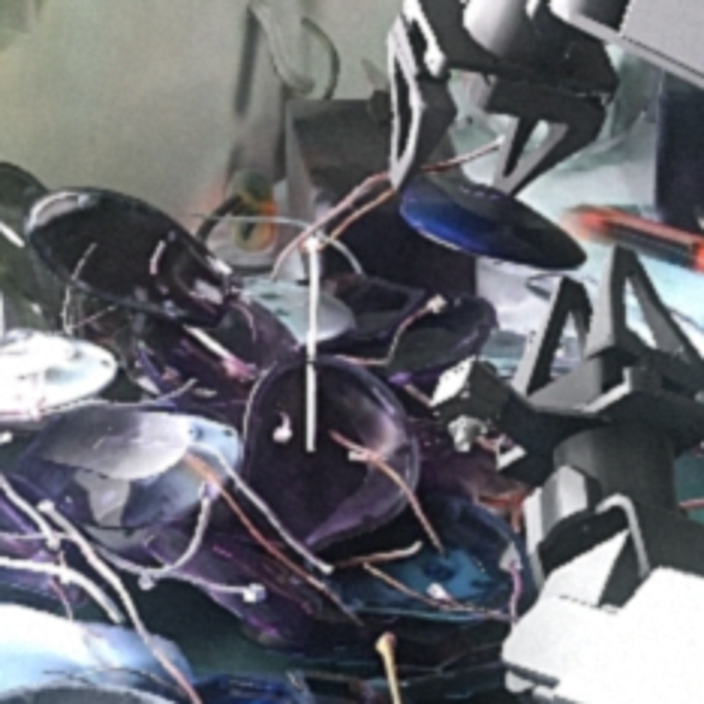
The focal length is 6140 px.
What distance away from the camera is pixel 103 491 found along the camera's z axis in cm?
311.4

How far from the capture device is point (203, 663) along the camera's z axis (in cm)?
311.4

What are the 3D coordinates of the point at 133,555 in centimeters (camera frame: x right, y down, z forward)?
(-11.3, 10.5, 319.1)

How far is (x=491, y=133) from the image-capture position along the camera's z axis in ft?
12.481

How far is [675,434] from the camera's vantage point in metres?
2.932

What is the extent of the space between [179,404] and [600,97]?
0.268 m

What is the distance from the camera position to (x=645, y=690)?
2.633 metres

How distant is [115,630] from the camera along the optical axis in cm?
305.7

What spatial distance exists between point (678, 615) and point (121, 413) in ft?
1.844

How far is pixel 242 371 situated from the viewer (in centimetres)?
317.8

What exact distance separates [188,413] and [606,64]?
0.279m

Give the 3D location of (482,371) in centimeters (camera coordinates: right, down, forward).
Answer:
(6.2, 0.9, 288.6)

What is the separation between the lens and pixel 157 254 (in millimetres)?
3215

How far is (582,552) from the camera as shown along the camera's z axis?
292.5 cm

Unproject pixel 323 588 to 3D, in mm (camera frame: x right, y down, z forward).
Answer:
(-14, 119, 3100)
